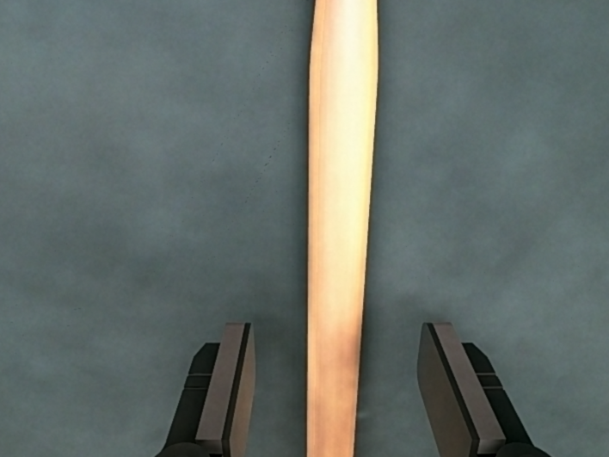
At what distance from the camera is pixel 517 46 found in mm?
103

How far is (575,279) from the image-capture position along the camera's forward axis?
0.13 metres

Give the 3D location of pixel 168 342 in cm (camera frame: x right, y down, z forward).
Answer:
(-4.3, 3.5, 14.7)

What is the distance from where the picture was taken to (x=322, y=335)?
0.13 m

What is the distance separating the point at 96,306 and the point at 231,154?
0.216ft

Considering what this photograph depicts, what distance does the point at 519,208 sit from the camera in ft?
0.40

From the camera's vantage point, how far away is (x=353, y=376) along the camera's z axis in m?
0.14

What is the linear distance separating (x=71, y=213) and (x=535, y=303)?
13.6cm

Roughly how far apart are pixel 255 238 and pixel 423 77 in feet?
0.20

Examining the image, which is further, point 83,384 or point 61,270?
point 83,384

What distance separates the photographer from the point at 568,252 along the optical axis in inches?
5.11

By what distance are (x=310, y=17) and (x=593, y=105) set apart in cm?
7.3

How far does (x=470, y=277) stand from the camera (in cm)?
13.4

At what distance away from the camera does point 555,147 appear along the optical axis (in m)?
0.12

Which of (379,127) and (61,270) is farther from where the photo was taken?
(61,270)

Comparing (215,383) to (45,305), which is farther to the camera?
(45,305)

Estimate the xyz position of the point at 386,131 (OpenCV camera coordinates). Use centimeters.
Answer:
(2.1, -2.5, 11.3)
